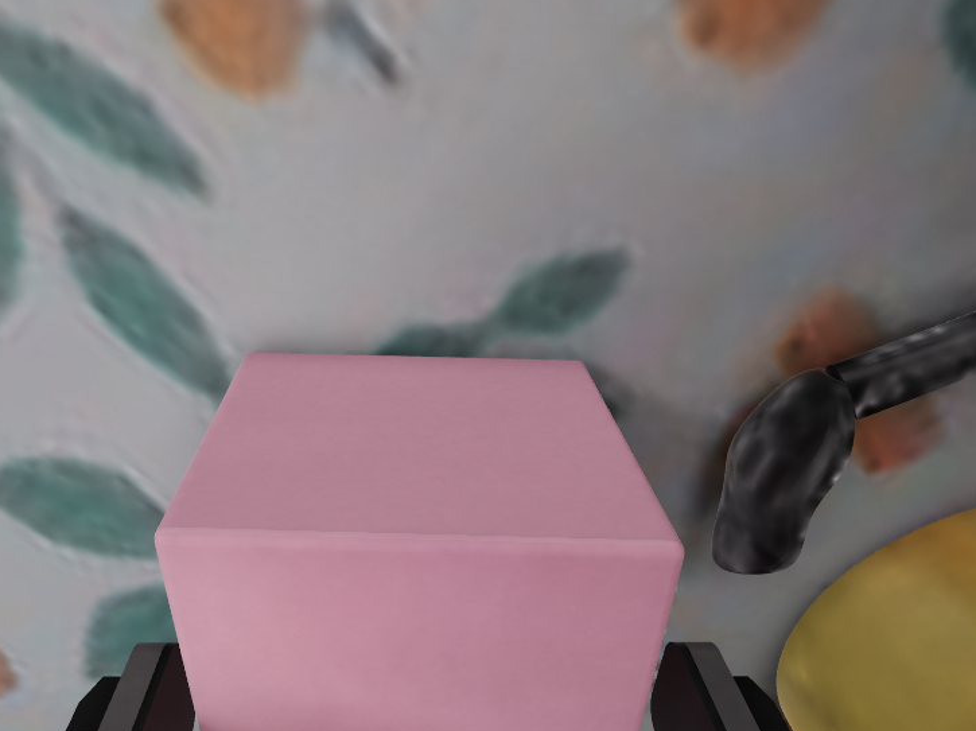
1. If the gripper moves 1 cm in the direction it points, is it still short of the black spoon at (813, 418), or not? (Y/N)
Y
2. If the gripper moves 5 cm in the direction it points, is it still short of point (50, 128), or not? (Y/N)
N
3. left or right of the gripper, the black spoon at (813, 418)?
right
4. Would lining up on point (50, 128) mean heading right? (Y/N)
N
